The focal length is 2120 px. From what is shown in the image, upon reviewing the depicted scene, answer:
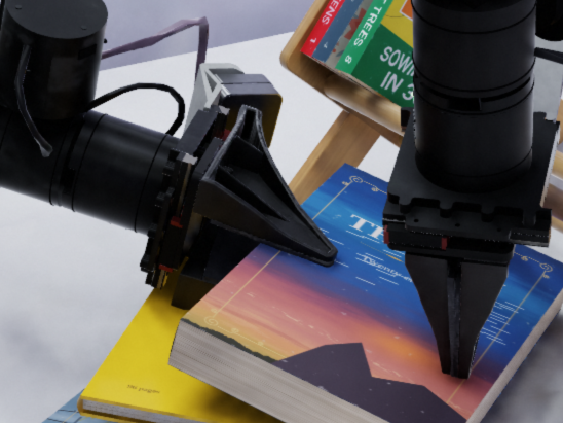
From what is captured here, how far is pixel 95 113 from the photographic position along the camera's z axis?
1169mm

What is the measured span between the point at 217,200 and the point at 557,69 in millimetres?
191

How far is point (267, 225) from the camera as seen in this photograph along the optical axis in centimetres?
111.3

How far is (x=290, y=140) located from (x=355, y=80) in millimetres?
230

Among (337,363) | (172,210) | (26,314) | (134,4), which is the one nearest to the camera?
(337,363)

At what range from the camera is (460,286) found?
102.0cm

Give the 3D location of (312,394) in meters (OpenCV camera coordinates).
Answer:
(0.015, 0.089, 1.025)

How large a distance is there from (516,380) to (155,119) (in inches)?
20.80

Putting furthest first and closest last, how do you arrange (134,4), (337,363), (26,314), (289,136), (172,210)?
(134,4)
(289,136)
(26,314)
(172,210)
(337,363)

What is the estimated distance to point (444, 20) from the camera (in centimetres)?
95.2

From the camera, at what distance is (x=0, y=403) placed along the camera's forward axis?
117.9 centimetres

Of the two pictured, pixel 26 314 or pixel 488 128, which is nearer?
pixel 488 128

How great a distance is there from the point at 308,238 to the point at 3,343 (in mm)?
227

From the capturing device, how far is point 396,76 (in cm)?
127.5

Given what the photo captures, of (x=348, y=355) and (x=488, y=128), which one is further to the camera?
(x=348, y=355)

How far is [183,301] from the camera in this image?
114.5 centimetres

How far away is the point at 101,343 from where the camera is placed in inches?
48.61

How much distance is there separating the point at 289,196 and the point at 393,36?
16.6 cm

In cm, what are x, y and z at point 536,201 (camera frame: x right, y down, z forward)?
(12.1, -0.5, 100.2)

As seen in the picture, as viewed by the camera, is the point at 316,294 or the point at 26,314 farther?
the point at 26,314

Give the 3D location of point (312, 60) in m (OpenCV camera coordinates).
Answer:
(0.020, -0.095, 1.324)

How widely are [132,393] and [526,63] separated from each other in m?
0.267

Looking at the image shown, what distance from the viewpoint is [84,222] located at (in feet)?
4.626
